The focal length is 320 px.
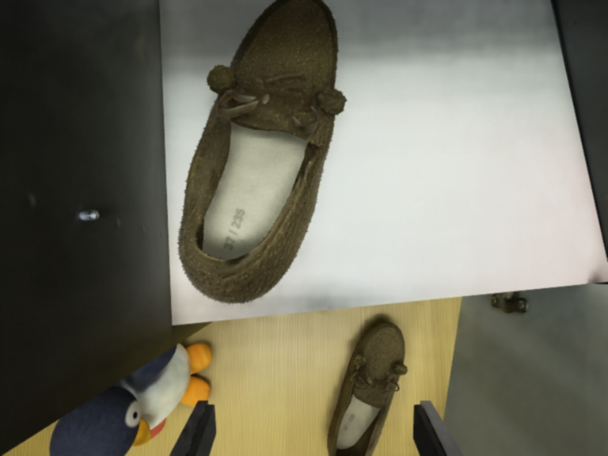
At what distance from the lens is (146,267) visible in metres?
0.225

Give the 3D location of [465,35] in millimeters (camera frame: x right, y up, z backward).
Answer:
(151, 180, -301)

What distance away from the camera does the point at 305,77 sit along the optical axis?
22.1cm

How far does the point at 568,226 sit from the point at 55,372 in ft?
1.206

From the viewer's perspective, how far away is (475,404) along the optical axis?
382 mm

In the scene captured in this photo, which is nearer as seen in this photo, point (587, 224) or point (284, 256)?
point (284, 256)

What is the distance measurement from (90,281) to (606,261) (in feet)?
1.256

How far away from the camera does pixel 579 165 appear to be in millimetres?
286

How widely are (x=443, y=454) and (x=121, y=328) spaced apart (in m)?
0.173

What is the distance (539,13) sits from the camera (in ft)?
1.003

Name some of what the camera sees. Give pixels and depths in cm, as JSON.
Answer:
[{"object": "brown fuzzy slipper", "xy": [248, 218], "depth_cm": 24.3}]

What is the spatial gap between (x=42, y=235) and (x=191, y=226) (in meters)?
0.070

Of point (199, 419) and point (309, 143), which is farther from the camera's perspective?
point (309, 143)

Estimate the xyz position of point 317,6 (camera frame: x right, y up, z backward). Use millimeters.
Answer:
(10, 166, -242)

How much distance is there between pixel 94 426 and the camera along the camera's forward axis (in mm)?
362

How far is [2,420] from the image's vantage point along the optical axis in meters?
0.110

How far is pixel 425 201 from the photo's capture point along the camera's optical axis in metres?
0.279

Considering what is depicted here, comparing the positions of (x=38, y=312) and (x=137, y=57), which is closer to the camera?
(x=38, y=312)
